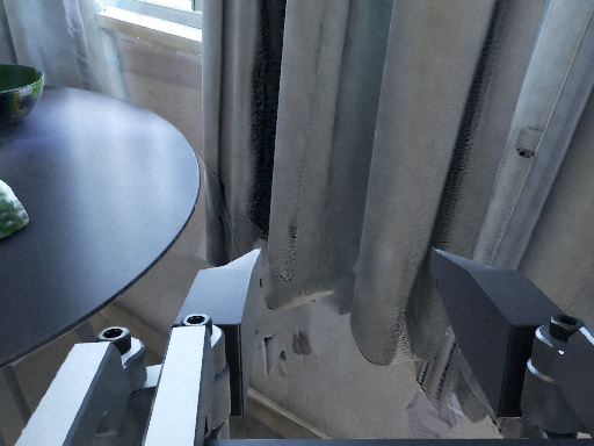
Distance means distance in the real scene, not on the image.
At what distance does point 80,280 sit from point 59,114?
16.62 inches

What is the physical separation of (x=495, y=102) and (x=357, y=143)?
20.0cm

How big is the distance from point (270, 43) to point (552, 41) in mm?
306

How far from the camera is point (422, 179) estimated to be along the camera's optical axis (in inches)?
20.66

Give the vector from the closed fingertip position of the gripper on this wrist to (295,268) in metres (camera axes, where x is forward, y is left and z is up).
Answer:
(0.550, 0.017, -0.056)

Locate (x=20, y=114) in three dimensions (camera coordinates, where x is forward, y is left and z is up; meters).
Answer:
(0.713, 0.407, 0.160)

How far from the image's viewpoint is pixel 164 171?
25.82 inches

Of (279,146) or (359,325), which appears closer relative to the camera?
(279,146)

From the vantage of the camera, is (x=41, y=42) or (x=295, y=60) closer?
(x=295, y=60)

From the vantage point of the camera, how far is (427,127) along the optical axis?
1.621 feet

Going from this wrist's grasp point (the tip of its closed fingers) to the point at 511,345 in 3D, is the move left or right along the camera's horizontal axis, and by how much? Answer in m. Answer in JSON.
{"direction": "right", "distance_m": 0.025}

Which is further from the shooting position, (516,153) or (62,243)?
(516,153)

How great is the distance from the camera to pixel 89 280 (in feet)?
1.547

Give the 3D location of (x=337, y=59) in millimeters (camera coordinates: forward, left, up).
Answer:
(547, -45, 184)

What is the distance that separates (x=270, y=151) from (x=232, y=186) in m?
0.086

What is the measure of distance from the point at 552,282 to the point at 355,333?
285 mm

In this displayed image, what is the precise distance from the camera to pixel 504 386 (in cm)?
9.3

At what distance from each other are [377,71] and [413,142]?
0.430 ft

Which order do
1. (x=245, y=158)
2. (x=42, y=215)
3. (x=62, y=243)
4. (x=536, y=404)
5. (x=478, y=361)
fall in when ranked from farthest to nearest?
(x=245, y=158) → (x=42, y=215) → (x=62, y=243) → (x=478, y=361) → (x=536, y=404)

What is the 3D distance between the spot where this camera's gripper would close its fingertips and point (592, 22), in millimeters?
410

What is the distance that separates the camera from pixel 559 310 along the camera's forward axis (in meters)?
0.094

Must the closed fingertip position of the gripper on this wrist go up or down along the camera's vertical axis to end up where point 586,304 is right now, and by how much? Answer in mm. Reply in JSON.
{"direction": "down", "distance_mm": 76}

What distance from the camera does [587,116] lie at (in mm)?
436

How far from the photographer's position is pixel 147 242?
0.527 m

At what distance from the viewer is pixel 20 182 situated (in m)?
0.605

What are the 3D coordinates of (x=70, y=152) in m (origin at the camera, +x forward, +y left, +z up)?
(0.678, 0.317, 0.098)

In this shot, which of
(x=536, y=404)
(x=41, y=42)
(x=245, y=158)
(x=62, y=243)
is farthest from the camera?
(x=41, y=42)
